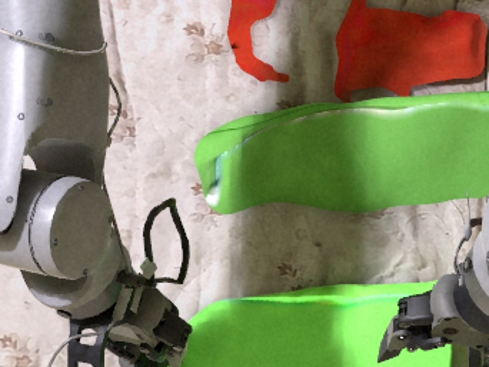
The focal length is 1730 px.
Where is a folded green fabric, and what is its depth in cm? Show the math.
Position in the image: (389, 139)
Endpoints: (356, 101), (366, 212)
Span in the image = √((366 - 356)² + (212 - 101)²) = 111 px
True span ≈ 10.0 cm
Distance from the camera = focal length × true span / span in the image = 1730 × 10.0 / 111 = 155.9 cm
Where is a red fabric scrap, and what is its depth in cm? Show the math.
Position in the image: (441, 56)
Endpoints: (337, 50), (484, 55)
Span in the image = √((484 - 337)² + (55 - 50)²) = 147 px
True span ≈ 13.5 cm
Distance from the camera = focal length × true span / span in the image = 1730 × 13.5 / 147 = 158.9 cm
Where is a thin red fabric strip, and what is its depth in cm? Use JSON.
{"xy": [246, 59], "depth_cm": 159.7}
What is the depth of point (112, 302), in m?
1.364
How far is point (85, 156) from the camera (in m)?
1.333
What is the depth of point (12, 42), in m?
1.269
